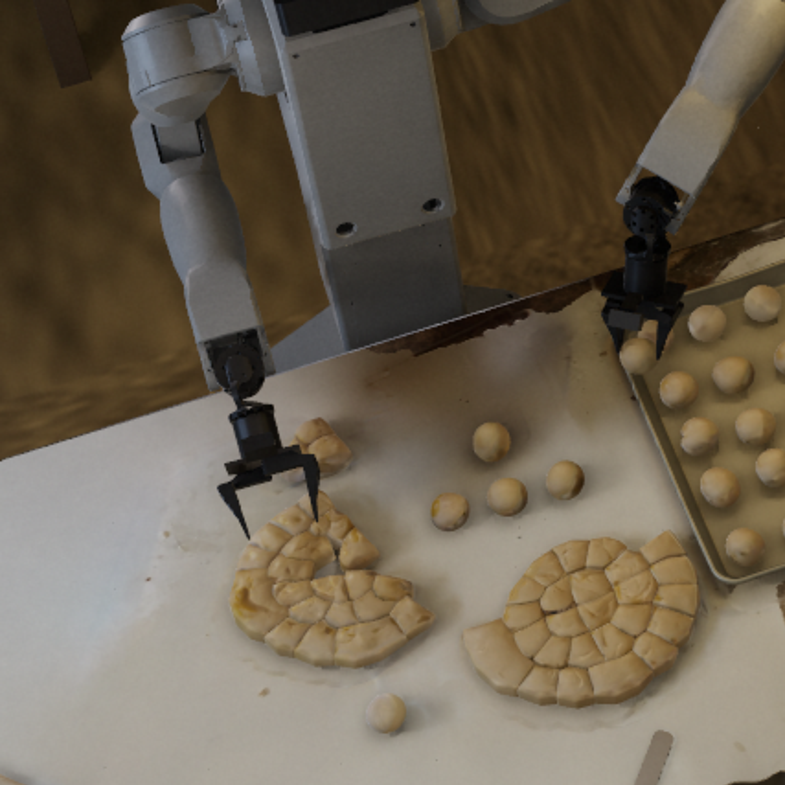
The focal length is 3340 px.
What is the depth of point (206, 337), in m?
4.449
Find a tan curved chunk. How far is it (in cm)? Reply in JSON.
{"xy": [250, 620], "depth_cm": 442.9}
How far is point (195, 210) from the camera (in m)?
4.546
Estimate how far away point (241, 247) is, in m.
4.552
